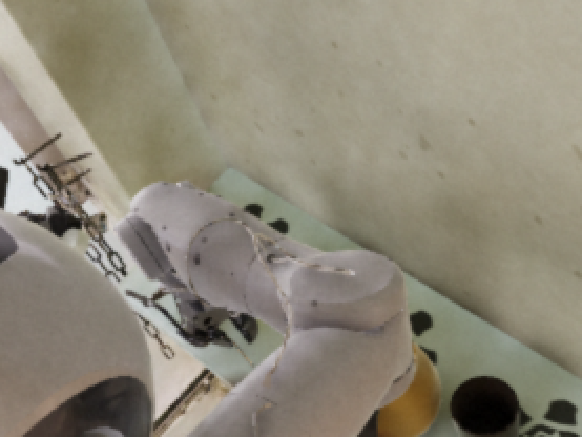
How much distance separates the camera from pixel (274,57)?
[1] 59.8 cm
[2] 177.1 cm
[3] 102.9 cm
[4] 304.8 cm
-> [3]
Next, the distance between pixel (471,257) and pixel (429,263).
[1] 21.4 cm
[2] 44.6 cm
[3] 93.0 cm
[4] 10.3 cm
-> [4]
How far back is pixel (471,257) relative to pixel (538,22), as seen by the camera?
[1] 35.9 cm
[2] 73.3 cm
-> [1]
Pixel (398,368) — depth?
[1] 263.7 cm
[2] 71.7 cm
[3] 137.5 cm
-> [2]
What is the depth value of pixel (515,167)?
[1] 84.3 cm
[2] 159.1 cm
-> [1]
What distance is pixel (135,381) from the camera at?
[1] 143.0 cm
[2] 95.4 cm
[3] 63.6 cm
[4] 42.4 cm
-> [3]
How far away does pixel (429,263) sit from the point where this was shot?
[1] 215.6 cm
[2] 113.9 cm
-> [2]
